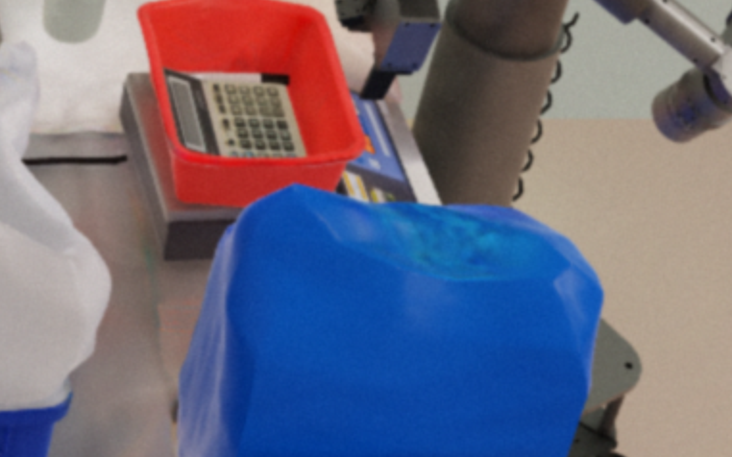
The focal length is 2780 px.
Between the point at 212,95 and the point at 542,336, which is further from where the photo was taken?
the point at 212,95

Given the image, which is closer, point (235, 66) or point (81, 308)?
point (81, 308)

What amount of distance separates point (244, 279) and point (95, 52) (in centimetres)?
79.4

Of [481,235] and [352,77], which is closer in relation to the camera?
[481,235]

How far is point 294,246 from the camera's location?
8.582ft

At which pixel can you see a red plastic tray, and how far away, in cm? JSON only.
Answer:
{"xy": [319, 85], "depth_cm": 315.6}

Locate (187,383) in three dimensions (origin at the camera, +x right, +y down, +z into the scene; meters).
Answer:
(-0.185, 0.160, 2.875)

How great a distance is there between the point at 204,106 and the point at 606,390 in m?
0.970

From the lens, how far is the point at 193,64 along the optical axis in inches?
126.93

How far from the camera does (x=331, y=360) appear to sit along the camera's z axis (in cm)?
262.7

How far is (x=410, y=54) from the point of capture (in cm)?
275.9

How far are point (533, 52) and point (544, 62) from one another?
0.86 inches

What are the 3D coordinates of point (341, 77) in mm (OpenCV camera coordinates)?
(-28, -170, 3125)

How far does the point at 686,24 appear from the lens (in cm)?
270.7

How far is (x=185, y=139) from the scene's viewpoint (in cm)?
309.5

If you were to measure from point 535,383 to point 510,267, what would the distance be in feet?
0.375

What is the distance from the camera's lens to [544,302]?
2.676 meters

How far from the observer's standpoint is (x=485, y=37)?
11.437 feet
